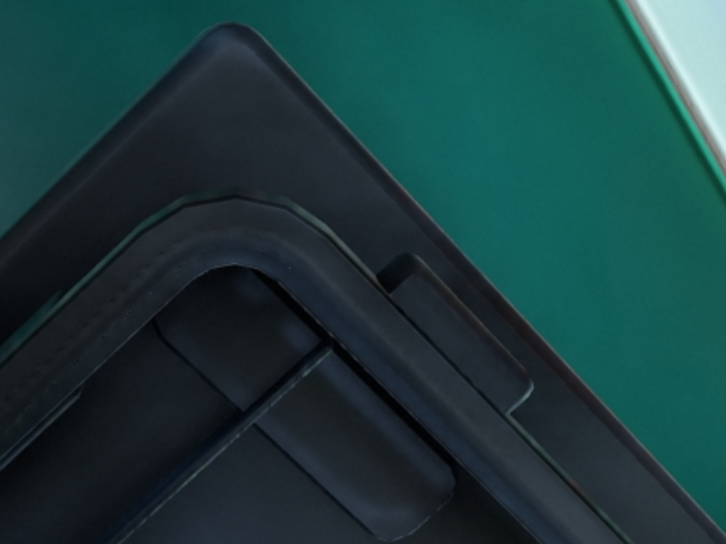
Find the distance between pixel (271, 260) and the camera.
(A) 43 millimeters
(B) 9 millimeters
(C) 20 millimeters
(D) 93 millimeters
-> D
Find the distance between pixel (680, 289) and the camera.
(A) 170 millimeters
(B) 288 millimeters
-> B
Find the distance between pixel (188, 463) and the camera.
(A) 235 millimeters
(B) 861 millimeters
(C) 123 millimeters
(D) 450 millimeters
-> C
